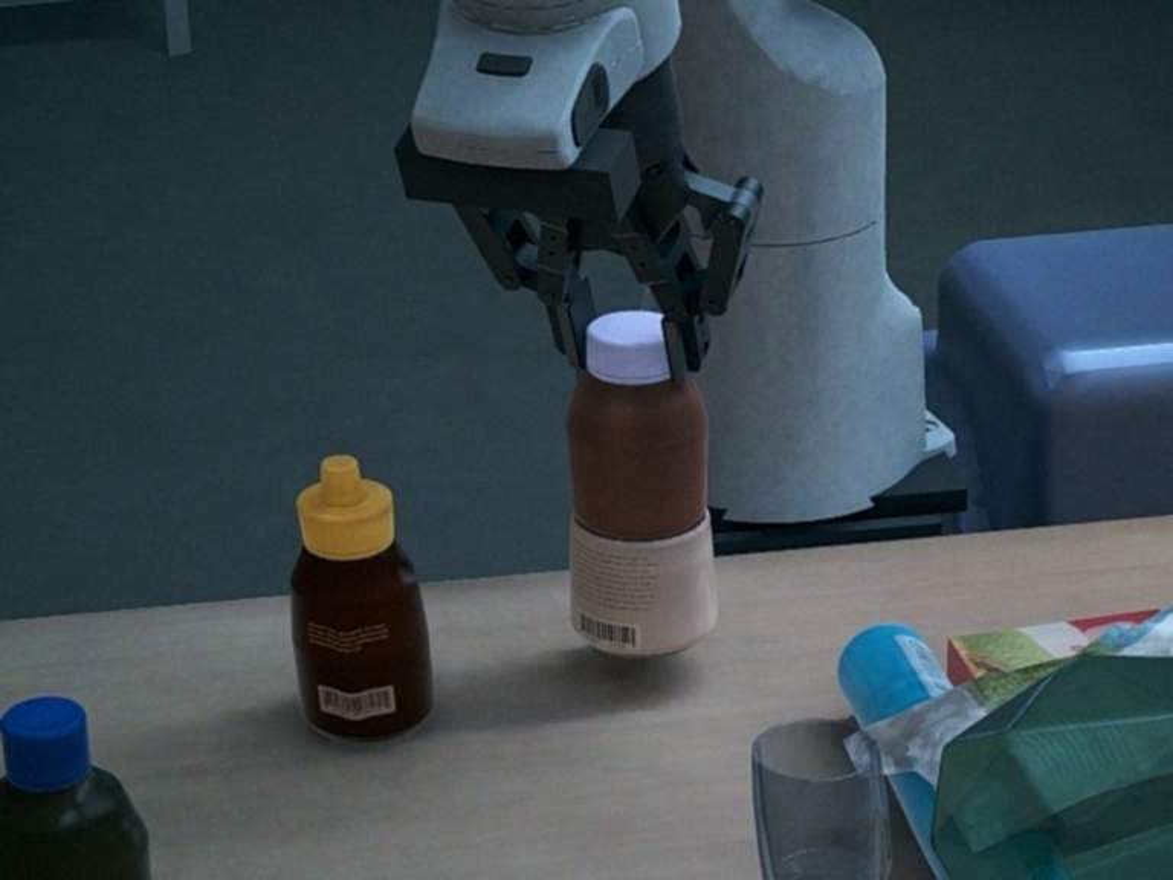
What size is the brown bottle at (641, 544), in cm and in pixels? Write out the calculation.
Actual span: about 12.4 cm
Opposite edges: (638, 385), (644, 658)
Apparent span = sqrt((644 - 638)^2 + (658 - 385)^2) = 273 px
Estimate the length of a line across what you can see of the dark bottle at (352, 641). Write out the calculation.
Actual span: about 5.9 cm
Opposite edges: (293, 648), (429, 634)
Apparent span = sqrt((429 - 293)^2 + (648 - 634)^2) = 137 px
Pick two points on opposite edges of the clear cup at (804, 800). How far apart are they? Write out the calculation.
Actual span: about 5.2 cm
Opposite edges: (753, 804), (887, 796)
Apparent span = sqrt((887 - 753)^2 + (804 - 796)^2) = 134 px
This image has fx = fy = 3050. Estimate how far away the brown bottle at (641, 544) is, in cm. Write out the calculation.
Depth = focal length * actual span / apparent span = 3050 * 12.4 / 273 = 138.5 cm
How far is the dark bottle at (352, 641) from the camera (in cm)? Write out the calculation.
Depth = focal length * actual span / apparent span = 3050 * 5.9 / 137 = 131.4 cm
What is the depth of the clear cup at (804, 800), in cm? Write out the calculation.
Depth = focal length * actual span / apparent span = 3050 * 5.2 / 134 = 118.4 cm
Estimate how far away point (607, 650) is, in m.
1.350
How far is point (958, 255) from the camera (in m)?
1.783
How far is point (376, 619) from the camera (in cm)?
130.0
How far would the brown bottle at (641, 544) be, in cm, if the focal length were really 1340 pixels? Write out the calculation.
Depth = focal length * actual span / apparent span = 1340 * 12.4 / 273 = 60.9 cm
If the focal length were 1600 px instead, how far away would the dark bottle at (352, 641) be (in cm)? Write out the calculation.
Depth = focal length * actual span / apparent span = 1600 * 5.9 / 137 = 68.9 cm
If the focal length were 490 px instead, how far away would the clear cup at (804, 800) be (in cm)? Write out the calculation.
Depth = focal length * actual span / apparent span = 490 * 5.2 / 134 = 19.0 cm
